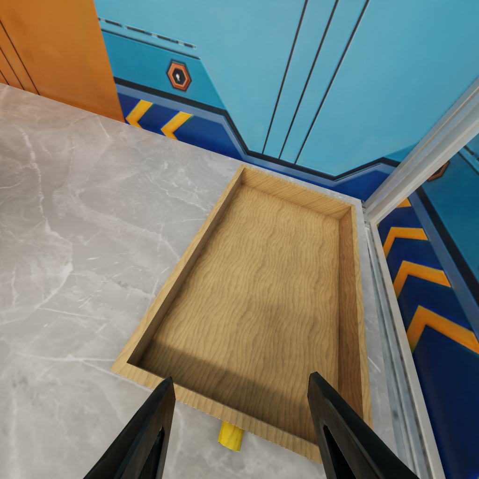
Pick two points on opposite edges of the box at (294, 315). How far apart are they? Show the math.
Physical span ≈ 30.1 cm
Opposite edges: (218, 435), (356, 220)
Apparent span = √((356 − 218)² + (435 − 220)²) = 255 px
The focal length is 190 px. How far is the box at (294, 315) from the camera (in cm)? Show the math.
Depth = focal length × physical span ÷ apparent span = 190 × 30.1 ÷ 255 = 22.4 cm
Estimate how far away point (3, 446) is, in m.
0.140
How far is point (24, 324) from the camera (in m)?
0.184
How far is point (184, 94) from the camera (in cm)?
37.0
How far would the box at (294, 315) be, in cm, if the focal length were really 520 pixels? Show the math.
Depth = focal length × physical span ÷ apparent span = 520 × 30.1 ÷ 255 = 61.4 cm
